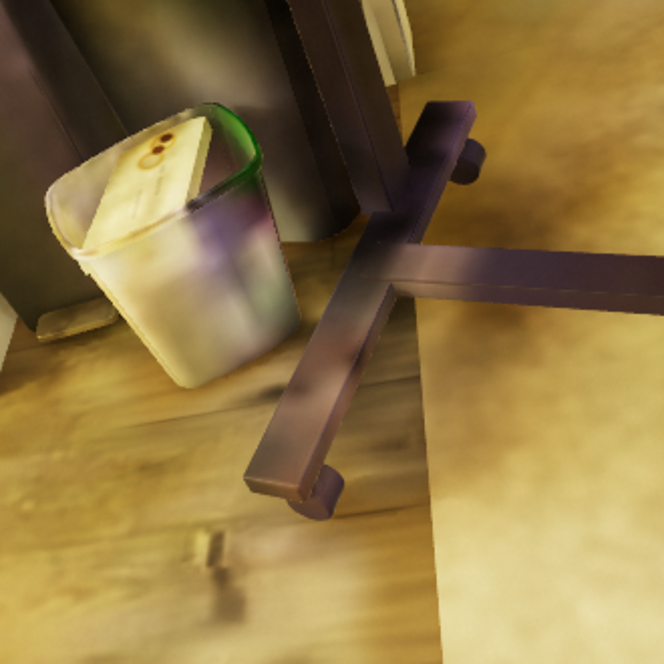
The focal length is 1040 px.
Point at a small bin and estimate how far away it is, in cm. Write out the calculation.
Pixel: (190, 296)
Endpoints: (128, 138), (254, 359)
Apparent size = sqrt((254 - 128)^2 + (359 - 138)^2) = 254 px
Physical size: about 32.9 cm
Depth = focal length * physical size / apparent size = 1040 * 32.9 / 254 = 134.7 cm
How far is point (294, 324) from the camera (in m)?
1.380
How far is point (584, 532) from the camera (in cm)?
104.6
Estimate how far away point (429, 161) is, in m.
1.369
